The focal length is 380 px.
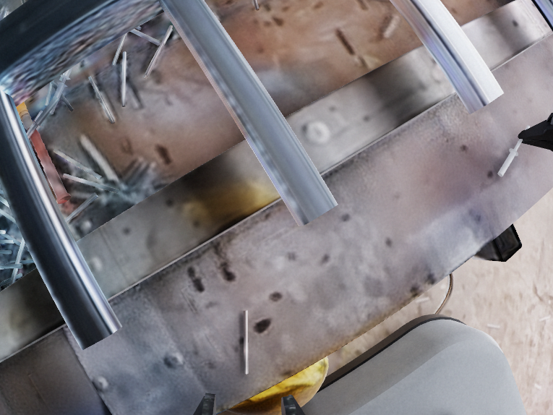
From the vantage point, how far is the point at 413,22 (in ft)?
0.680

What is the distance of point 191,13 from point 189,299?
175 mm

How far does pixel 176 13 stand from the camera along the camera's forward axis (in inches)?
7.10

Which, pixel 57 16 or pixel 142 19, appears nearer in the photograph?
pixel 57 16

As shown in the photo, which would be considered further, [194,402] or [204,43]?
[194,402]

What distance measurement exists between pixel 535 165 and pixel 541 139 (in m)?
0.036

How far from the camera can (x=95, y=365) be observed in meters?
0.231

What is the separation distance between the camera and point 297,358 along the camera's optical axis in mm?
244

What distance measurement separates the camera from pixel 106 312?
0.173 metres

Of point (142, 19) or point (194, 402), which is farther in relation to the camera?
point (194, 402)

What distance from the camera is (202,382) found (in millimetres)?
237

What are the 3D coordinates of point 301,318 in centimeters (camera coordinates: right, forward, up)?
(1.7, 24.6, -7.4)

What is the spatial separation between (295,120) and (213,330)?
0.144 m

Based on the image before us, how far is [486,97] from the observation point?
19.3 cm

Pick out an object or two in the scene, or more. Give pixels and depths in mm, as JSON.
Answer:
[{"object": "red cylindrical rod", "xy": [52, 177], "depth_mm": 232}]

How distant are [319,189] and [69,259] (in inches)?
4.95

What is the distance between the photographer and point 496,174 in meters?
0.268

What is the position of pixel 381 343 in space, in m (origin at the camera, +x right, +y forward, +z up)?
(0.261, 0.874, -0.332)
